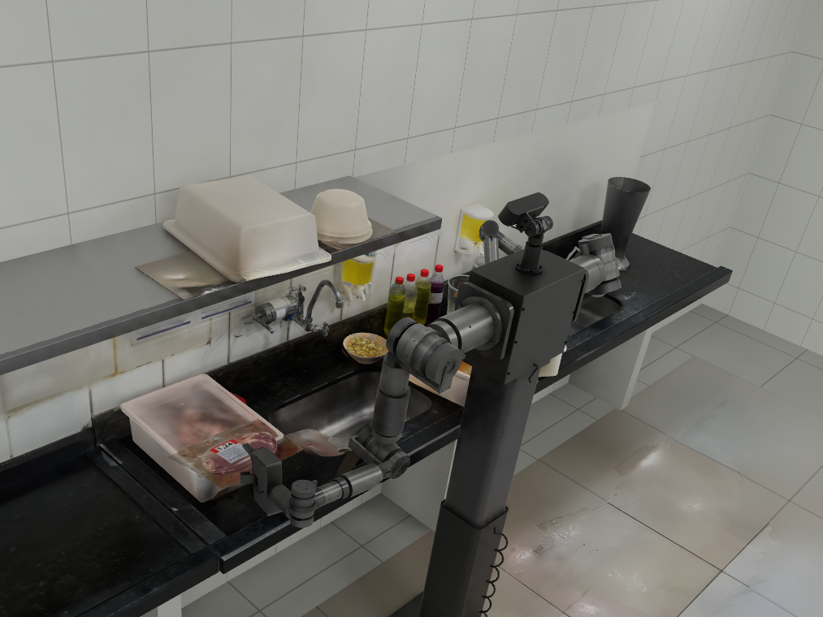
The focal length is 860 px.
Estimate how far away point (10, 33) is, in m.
1.784
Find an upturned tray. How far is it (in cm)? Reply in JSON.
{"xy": [231, 217], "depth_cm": 204.8}
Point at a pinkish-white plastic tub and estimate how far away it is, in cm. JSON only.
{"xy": [201, 408], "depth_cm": 247.1}
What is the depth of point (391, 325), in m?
3.128
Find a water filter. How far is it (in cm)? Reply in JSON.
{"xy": [262, 310], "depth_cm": 264.4}
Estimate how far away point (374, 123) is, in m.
2.680
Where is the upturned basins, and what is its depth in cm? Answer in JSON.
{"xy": [334, 217], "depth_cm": 224.7}
